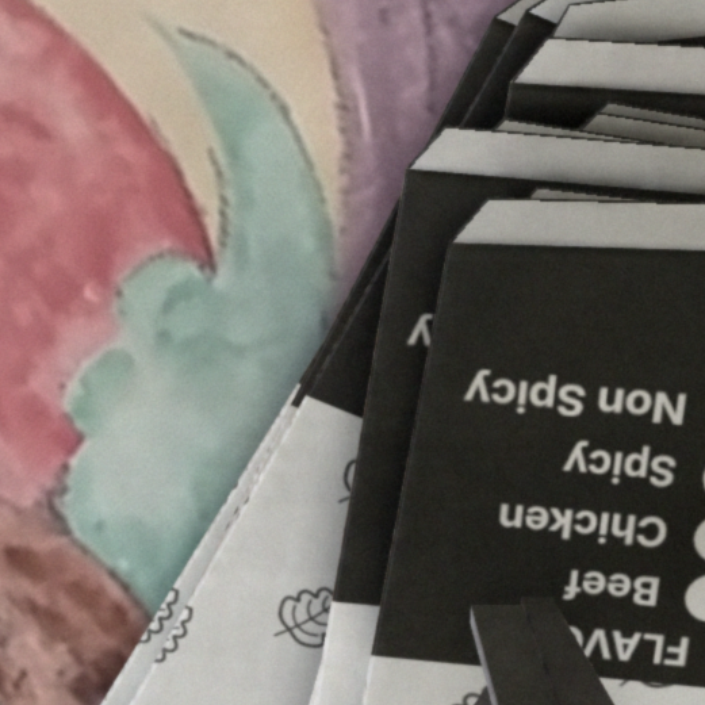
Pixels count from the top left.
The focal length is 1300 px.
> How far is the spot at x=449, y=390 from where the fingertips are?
0.054 m
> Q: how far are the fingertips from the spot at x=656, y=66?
0.116 m
